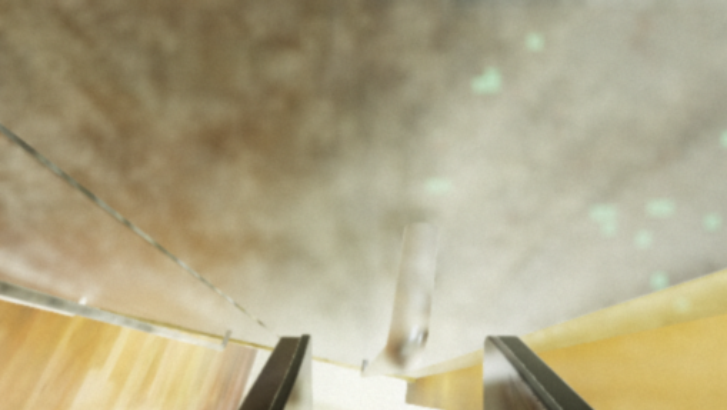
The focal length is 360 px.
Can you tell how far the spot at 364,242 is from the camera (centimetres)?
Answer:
11.5 cm
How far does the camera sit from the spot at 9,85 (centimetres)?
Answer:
7.7 cm
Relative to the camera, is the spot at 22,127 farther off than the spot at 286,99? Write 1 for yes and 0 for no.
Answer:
1
